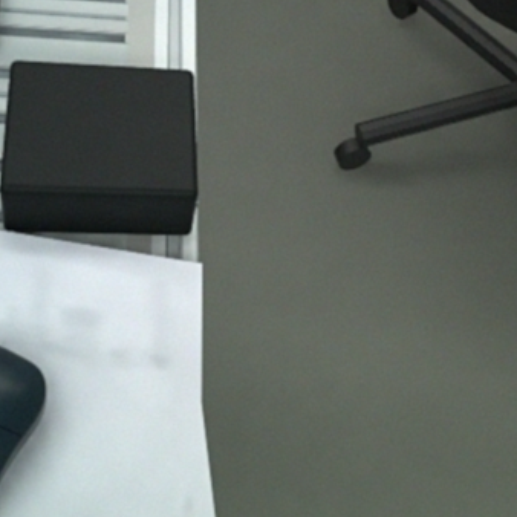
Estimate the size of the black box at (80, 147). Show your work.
Real size ≈ 11.9 cm
Endpoints: (3, 145), (197, 151)
Size in pixels = √((197 - 3)² + (151 - 145)²) = 194 px
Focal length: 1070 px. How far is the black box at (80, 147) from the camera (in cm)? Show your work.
Depth = focal length × real size / size in pixels = 1070 × 11.9 / 194 = 65.6 cm
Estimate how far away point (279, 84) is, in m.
1.79
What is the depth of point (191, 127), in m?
0.69
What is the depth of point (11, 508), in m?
0.57
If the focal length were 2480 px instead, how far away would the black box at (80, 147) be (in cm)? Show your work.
Depth = focal length × real size / size in pixels = 2480 × 11.9 / 194 = 152.1 cm
